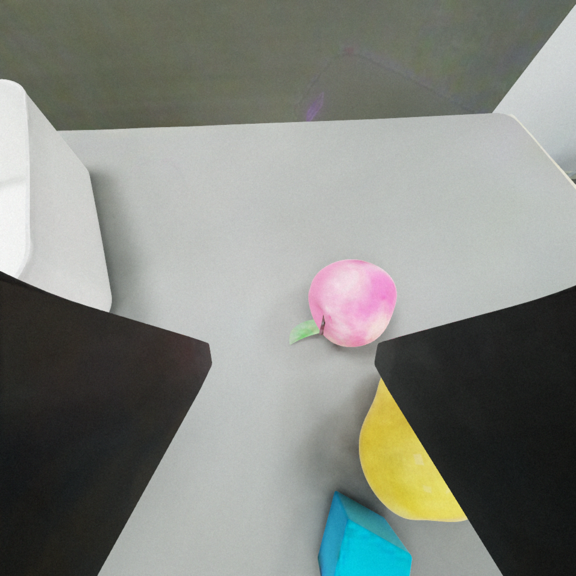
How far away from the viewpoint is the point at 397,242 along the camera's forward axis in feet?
0.831

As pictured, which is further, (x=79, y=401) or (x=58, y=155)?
(x=58, y=155)

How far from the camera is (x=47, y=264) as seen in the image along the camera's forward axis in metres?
0.148

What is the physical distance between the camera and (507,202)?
27.9 cm

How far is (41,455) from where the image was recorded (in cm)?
3.2

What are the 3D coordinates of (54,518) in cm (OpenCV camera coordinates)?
(-3.7, 3.6, 3.4)

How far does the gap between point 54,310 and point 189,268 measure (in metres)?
0.219

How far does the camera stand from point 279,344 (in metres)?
0.205

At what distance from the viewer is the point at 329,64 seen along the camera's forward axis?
40.7cm

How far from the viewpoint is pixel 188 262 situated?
24.0cm

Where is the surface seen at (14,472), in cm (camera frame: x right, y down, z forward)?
(-3.7, 2.5, 2.9)

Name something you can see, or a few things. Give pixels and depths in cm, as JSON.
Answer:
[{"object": "pink peach", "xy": [338, 310], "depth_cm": 15.2}]

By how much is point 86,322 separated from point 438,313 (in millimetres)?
264

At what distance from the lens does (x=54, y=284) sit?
153mm

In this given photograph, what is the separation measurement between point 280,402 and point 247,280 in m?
0.123

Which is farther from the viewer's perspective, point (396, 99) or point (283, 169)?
point (396, 99)

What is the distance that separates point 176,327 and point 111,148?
1.003ft

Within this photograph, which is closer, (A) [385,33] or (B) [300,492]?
(B) [300,492]
